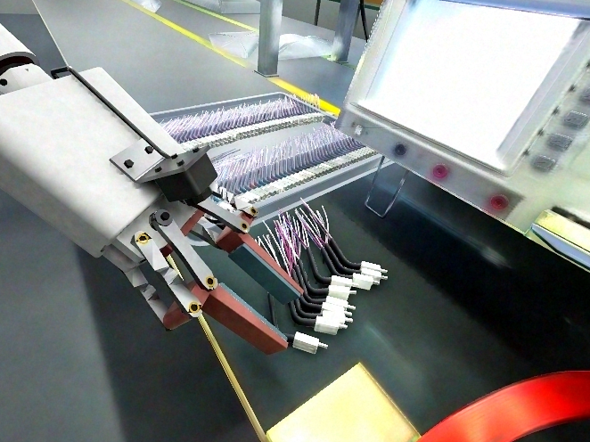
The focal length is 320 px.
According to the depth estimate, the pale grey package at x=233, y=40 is 41.2 inches from the camera.
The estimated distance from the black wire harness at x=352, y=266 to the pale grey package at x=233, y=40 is 40.4 inches.
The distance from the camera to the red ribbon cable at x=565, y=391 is 7.4 inches.
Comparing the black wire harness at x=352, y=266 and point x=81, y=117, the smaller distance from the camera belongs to point x=81, y=117.
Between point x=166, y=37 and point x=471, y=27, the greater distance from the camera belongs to point x=166, y=37.
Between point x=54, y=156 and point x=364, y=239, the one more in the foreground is point x=54, y=156.
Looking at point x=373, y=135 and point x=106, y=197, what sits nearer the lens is point x=106, y=197.
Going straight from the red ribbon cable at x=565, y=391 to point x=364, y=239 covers 7.7 inches.
